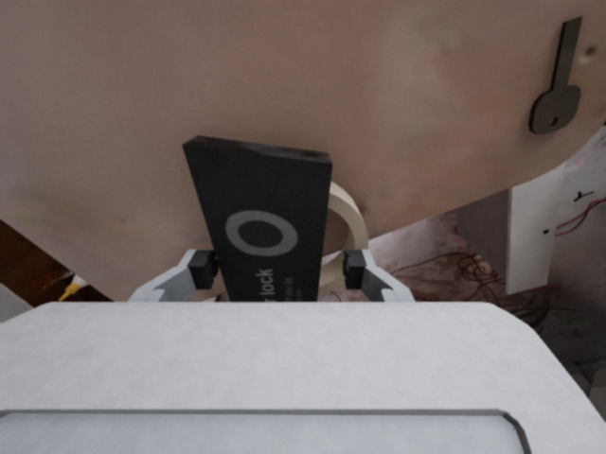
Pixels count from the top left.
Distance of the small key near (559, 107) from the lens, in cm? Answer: Close to 13.5 centimetres.
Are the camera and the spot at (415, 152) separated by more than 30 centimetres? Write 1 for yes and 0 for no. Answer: 0
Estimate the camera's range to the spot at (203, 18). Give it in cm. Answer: It's roughly 11.5 centimetres from the lens.
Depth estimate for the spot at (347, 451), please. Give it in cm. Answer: Roughly 6.1 centimetres from the viewpoint.
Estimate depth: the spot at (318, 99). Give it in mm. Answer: About 134 millimetres from the camera.
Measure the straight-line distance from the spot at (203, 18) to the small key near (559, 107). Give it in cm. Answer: Approximately 19.6 centimetres.
